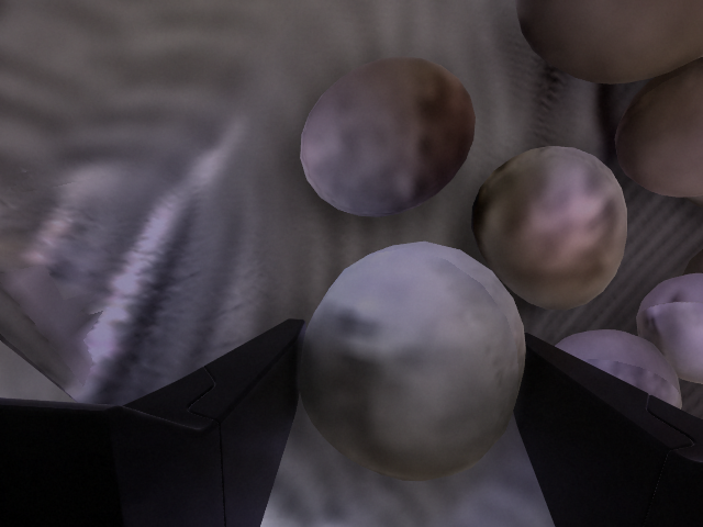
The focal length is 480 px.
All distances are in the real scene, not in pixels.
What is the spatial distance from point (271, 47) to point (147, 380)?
0.311 ft

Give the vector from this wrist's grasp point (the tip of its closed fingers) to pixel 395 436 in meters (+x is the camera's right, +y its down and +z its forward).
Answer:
(-0.003, 0.012, -0.026)

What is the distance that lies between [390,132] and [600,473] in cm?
7.6

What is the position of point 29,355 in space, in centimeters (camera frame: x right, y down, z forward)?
(-6.9, 2.0, 10.2)

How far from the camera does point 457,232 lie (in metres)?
0.140

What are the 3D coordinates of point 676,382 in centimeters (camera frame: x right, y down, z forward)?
(8.3, 3.1, 12.2)

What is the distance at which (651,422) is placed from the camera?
0.067 meters

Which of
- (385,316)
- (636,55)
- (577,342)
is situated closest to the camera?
(385,316)

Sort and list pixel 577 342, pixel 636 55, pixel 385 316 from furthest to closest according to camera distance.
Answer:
pixel 577 342, pixel 636 55, pixel 385 316

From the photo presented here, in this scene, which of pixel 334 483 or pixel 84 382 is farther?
pixel 334 483

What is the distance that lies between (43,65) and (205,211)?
0.162ft

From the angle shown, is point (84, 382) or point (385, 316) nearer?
point (385, 316)

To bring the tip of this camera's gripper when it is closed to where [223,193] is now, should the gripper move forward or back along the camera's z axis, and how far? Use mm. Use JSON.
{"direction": "forward", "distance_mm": 22}

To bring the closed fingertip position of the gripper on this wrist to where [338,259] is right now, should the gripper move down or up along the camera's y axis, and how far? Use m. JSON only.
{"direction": "up", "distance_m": 0.021}

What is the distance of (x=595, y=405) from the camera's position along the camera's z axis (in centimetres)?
7.4

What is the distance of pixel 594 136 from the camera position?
0.148m

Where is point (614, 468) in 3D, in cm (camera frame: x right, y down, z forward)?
(3.9, 3.0, 7.0)

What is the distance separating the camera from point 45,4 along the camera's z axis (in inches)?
3.74

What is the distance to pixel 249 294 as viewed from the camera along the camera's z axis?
0.439 feet

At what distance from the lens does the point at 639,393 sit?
77 millimetres

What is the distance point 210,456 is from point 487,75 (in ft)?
0.441

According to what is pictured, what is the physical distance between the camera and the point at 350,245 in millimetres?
140

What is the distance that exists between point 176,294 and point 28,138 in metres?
0.049

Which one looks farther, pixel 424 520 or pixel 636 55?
pixel 424 520

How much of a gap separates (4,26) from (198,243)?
6.2 cm

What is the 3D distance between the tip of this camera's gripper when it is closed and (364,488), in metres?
0.047

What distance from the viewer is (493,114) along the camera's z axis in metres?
0.146
